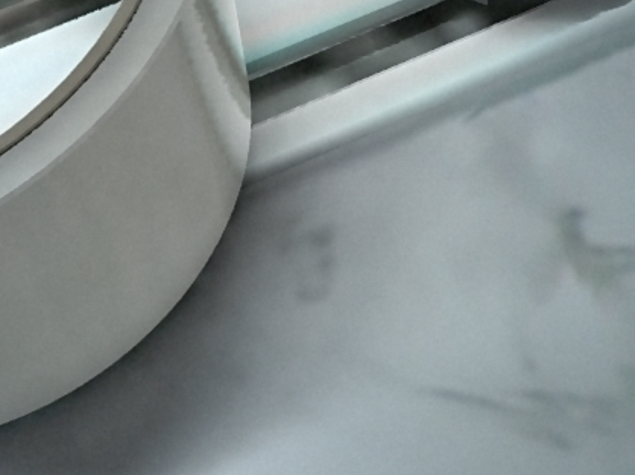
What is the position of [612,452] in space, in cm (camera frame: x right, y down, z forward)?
(3.3, 2.4, 13.2)

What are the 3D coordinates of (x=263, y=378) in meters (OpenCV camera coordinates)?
(-0.007, 0.017, 0.137)

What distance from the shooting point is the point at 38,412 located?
0.136 m

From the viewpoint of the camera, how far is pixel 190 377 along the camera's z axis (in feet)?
0.450

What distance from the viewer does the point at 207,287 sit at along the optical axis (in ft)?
0.467

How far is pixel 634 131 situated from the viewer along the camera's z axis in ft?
0.493

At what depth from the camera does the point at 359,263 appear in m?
0.143

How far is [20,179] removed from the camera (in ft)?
0.329

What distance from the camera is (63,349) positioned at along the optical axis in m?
0.126

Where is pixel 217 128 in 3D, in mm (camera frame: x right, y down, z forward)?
(-12, -13, 130)

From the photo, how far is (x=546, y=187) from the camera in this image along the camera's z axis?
0.147 m

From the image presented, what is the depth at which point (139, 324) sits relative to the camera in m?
0.135
